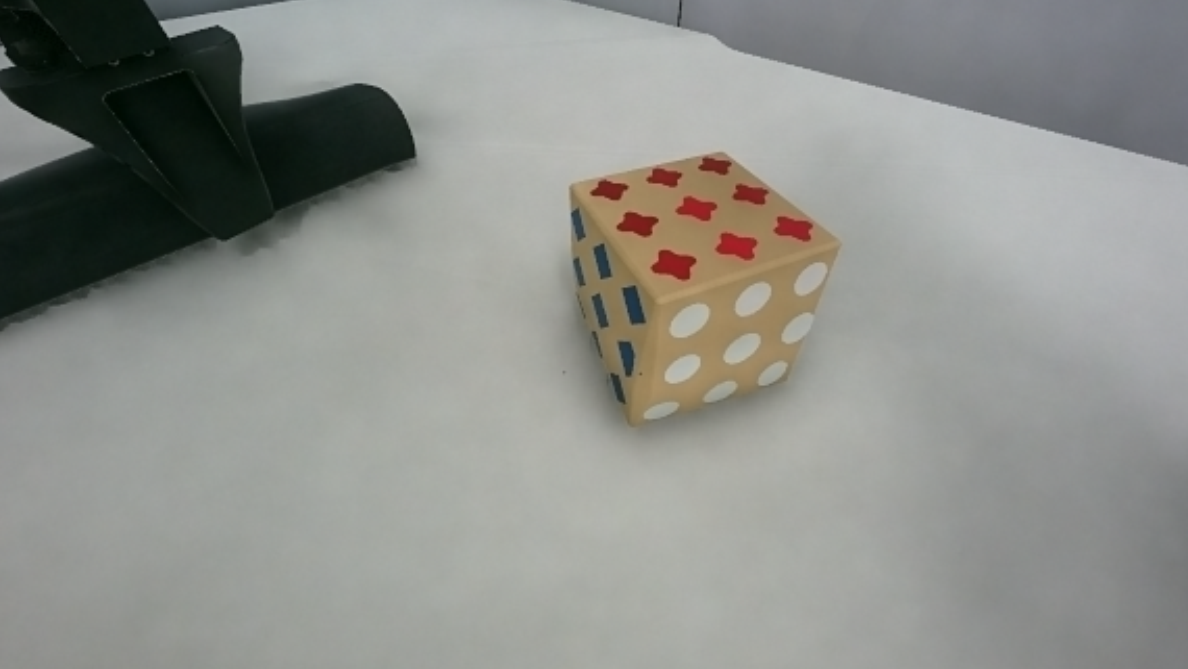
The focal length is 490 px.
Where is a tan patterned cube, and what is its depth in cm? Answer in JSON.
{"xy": [688, 324], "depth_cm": 11.8}
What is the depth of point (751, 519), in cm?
12.8
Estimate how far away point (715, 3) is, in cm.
44.3
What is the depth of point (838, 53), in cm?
39.8
